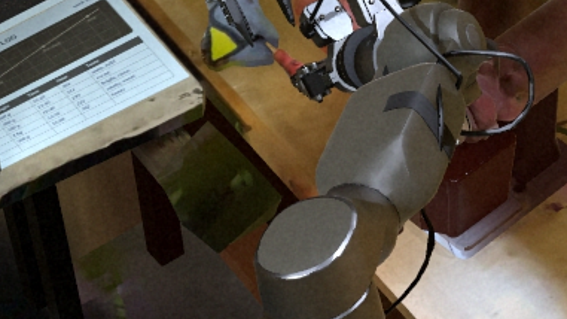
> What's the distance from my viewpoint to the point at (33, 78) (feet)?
7.3
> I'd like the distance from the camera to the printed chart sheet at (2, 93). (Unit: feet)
7.3
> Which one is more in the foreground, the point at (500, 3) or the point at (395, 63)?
point at (395, 63)
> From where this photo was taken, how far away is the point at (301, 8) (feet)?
7.3
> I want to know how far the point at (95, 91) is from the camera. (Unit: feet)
7.3
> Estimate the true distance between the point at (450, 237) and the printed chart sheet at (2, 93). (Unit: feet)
1.9
